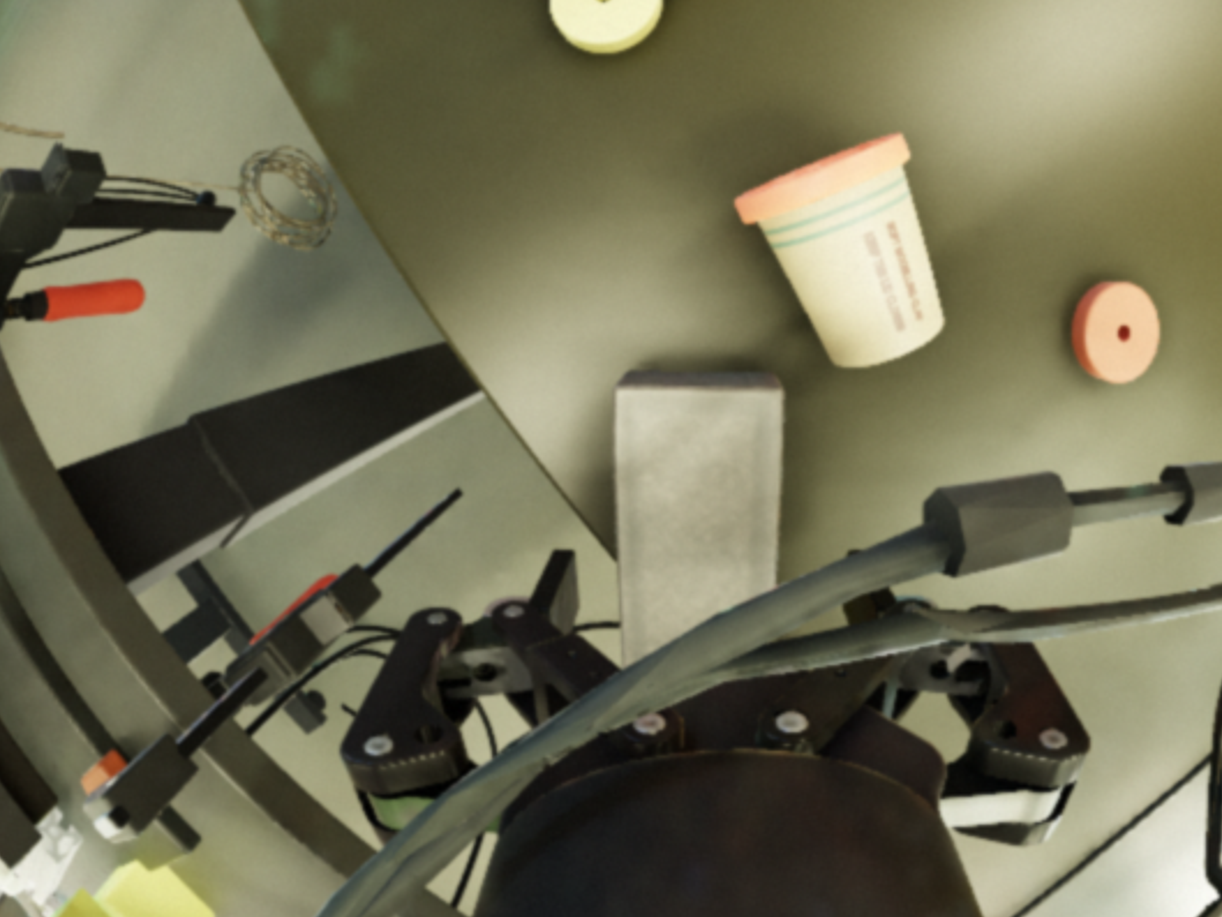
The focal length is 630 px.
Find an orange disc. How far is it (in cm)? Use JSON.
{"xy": [1121, 347], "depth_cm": 19.2}
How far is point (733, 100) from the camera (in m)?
0.192
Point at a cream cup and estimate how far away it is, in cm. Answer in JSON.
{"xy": [867, 229], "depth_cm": 15.4}
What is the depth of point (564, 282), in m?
0.204
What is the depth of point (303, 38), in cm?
18.7
